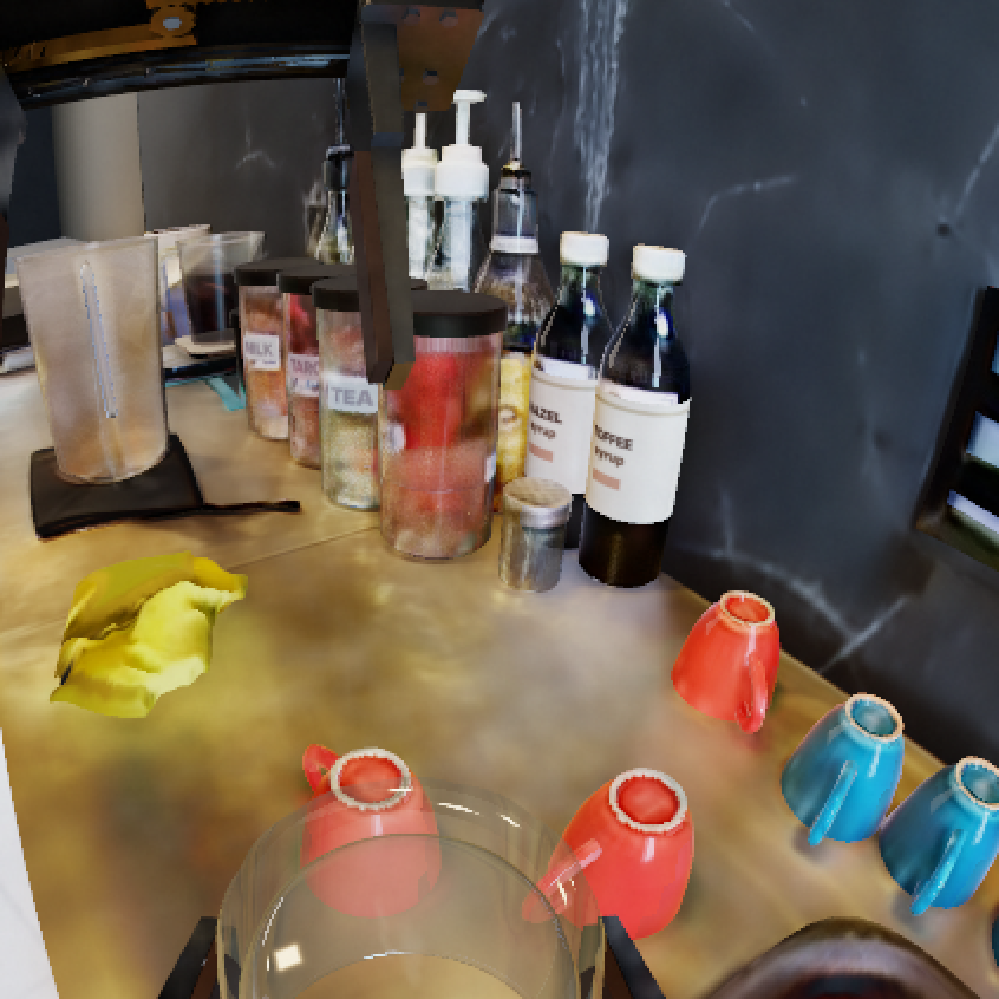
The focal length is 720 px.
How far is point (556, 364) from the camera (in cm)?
46.9
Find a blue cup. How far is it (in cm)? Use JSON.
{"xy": [839, 771], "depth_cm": 29.4}
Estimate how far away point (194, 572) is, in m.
0.468
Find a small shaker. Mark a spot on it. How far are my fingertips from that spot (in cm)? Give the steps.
Where the fingertips would meet: pixel (409, 962), depth ≈ 11.8 cm
Small shaker: pixel (534, 572), depth ≈ 48.1 cm
Ahead = object depth - fingertip depth = 48.1 - 11.8 = 36.3 cm
Right of the fingertips ≈ 8.9 cm
Down from the fingertips ≈ -7.7 cm
Total distance = sqrt(ahead^2 + right^2 + down^2) = sqrt(36.3^2 + 8.9^2 + (-7.7)^2) = 38.2 cm
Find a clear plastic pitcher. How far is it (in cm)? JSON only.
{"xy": [121, 369], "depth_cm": 58.6}
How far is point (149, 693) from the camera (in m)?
0.373
